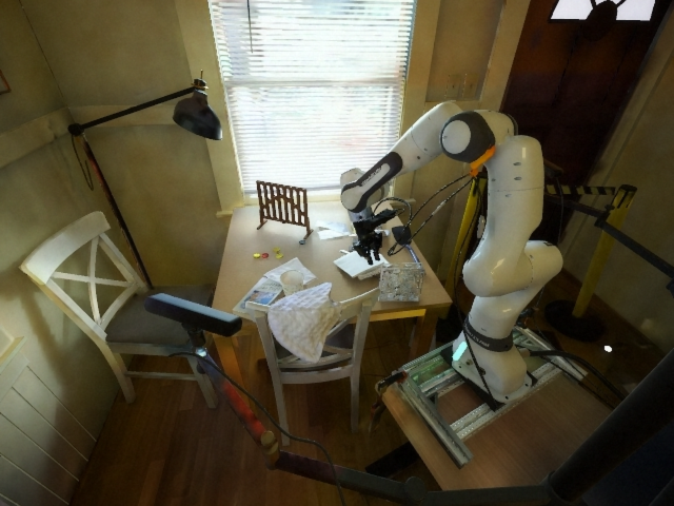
the white cloth at [304, 322]-the brown rack at [305, 197] closer to camera: white cloth
3D distance between the white chair at [340, 344] and the brown rack at [305, 197] (metres): 0.67
nearer item, the white napkin holder at [402, 297] vs the point at [591, 341]: white napkin holder at [402, 297]
dist the point at [120, 259] to the point at [421, 346] (metres): 1.46
the white chair at [340, 344] distance to camera (metres): 1.33
the point at [120, 259] observed depth (metres): 1.51
